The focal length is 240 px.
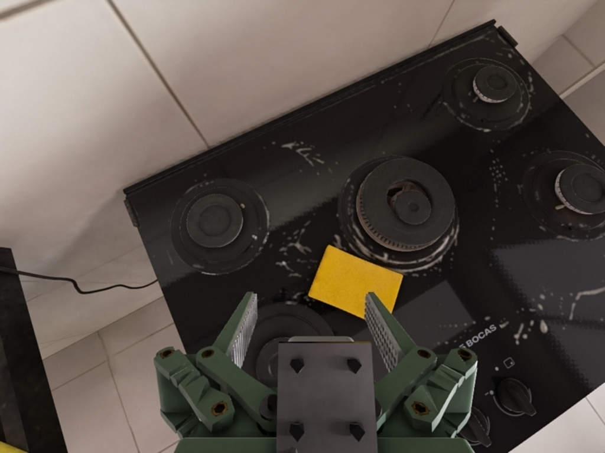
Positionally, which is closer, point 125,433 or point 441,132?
point 441,132

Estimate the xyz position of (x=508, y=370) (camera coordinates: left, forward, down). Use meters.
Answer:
(-0.293, 0.346, 0.204)

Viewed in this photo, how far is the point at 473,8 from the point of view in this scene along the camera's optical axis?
451 millimetres

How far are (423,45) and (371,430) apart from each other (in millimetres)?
616

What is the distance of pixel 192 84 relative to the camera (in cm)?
30.9

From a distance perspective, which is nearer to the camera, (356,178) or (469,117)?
(356,178)

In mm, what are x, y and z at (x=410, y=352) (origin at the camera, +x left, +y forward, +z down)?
(-53, 121, 62)

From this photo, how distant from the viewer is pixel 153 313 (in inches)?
47.58

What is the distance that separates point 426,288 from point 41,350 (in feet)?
4.85

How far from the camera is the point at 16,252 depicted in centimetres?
42.2

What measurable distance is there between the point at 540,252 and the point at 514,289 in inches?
3.01

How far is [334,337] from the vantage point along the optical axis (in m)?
0.09

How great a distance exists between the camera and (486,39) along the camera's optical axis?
48.2cm

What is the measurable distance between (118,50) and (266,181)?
231 mm

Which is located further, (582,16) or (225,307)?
(582,16)

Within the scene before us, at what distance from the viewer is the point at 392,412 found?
94mm

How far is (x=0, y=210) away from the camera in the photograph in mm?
333
